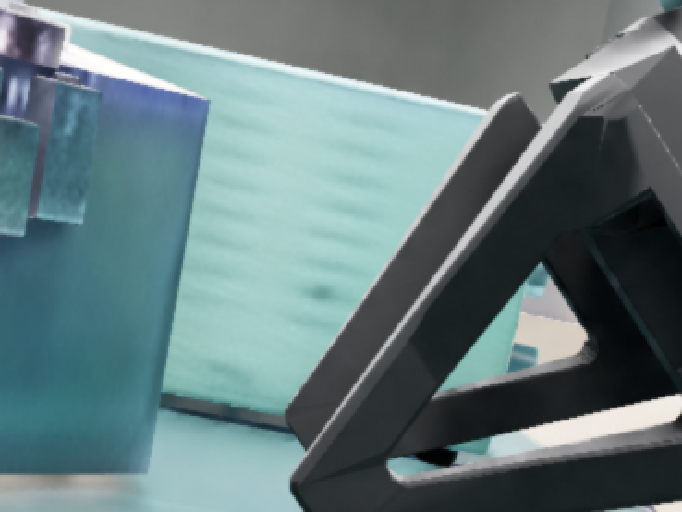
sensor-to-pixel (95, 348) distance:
16 inches.
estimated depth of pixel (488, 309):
11 inches.
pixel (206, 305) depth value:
21 inches.
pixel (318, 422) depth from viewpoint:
14 inches.
